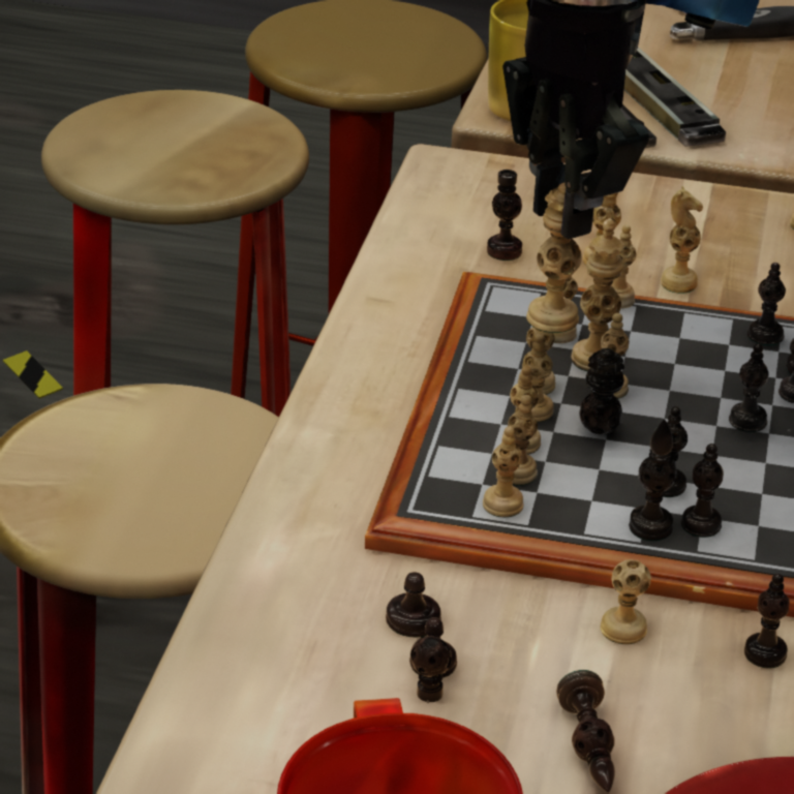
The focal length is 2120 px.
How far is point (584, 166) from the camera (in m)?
1.41
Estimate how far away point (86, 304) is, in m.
2.67
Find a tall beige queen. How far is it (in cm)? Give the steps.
Position in the image: (566, 263)
Endpoints: (551, 332), (559, 186)
Size in the image = √((559 − 551)² + (332 − 186)²) = 146 px
Real size ≈ 10.6 cm
Distance from the camera = focal length × real size ÷ size in the image = 2120 × 10.6 ÷ 146 = 153.9 cm
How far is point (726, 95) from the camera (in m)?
2.12
